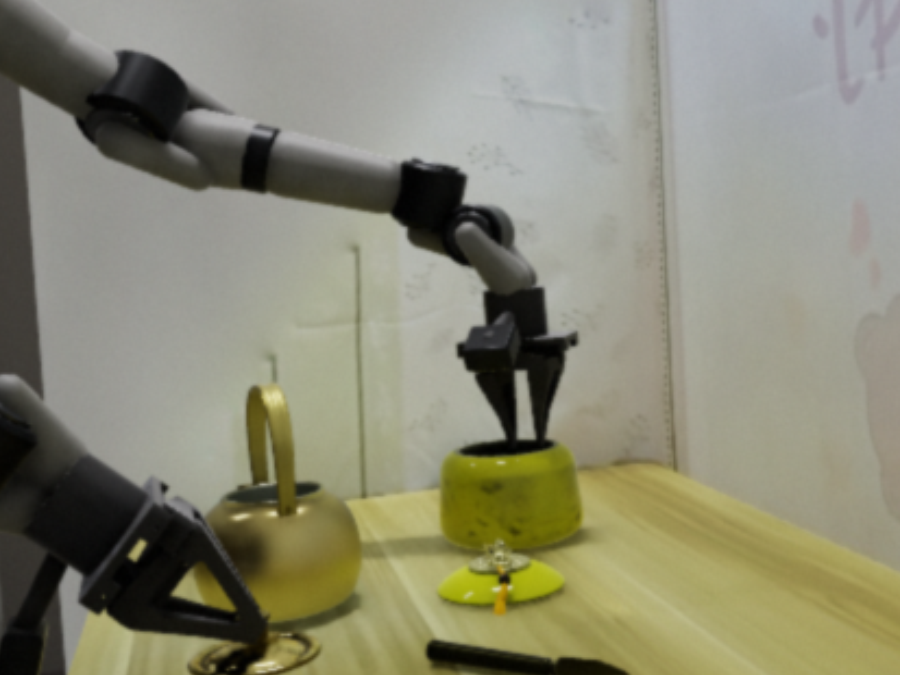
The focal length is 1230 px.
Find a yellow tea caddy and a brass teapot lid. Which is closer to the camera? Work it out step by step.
Yellow tea caddy: pixel (473, 480), depth ≈ 108.0 cm
Brass teapot lid: pixel (251, 665), depth ≈ 70.6 cm
Compare the depths: 70.6 < 108.0
Closer to the camera: brass teapot lid
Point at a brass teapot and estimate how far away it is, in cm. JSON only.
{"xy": [299, 569], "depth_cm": 90.4}
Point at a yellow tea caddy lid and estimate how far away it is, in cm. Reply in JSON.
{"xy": [539, 580], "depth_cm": 93.5}
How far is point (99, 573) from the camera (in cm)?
66.6
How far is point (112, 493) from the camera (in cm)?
69.2
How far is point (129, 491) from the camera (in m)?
0.702
